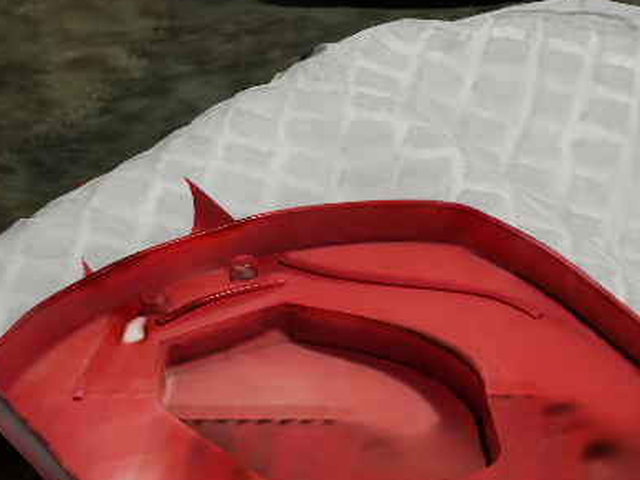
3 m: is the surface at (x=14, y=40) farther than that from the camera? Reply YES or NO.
NO.
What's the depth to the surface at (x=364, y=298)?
Approx. 0.894 m.
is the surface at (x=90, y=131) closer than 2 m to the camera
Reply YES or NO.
YES.
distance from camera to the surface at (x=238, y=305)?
Approx. 0.896 m.
